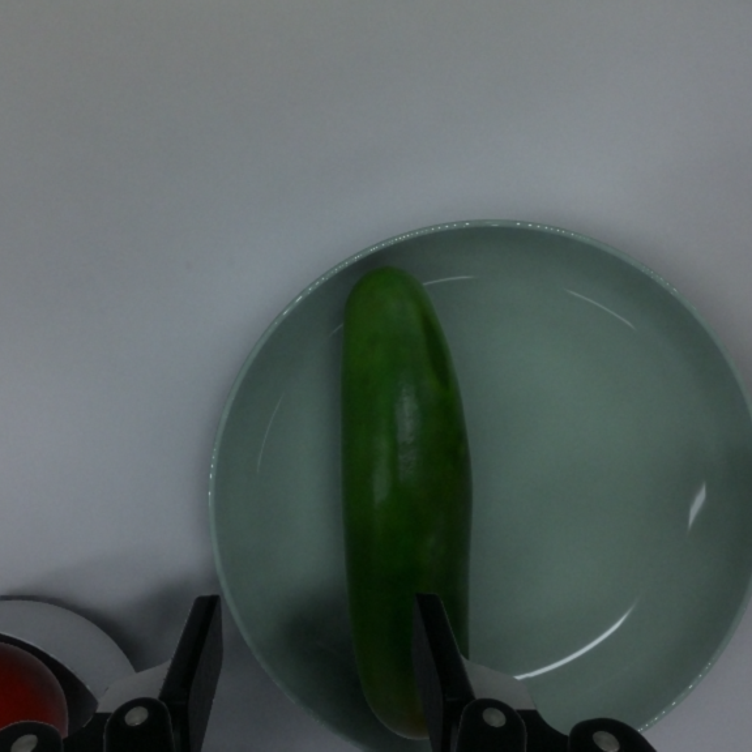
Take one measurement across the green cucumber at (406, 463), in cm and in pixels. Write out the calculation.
Actual size ≈ 15.7 cm
Opposite edges: (406, 271), (406, 737)
Apparent size = 737 - 271 = 466 px
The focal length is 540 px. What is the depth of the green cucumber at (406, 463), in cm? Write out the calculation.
Depth = focal length · actual size / apparent size = 540 · 15.7 / 466 = 18.2 cm
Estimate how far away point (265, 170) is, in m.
0.219
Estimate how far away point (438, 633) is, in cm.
12.9
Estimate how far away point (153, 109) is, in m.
0.219
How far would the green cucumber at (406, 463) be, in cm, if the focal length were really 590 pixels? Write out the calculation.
Depth = focal length · actual size / apparent size = 590 · 15.7 / 466 = 19.9 cm
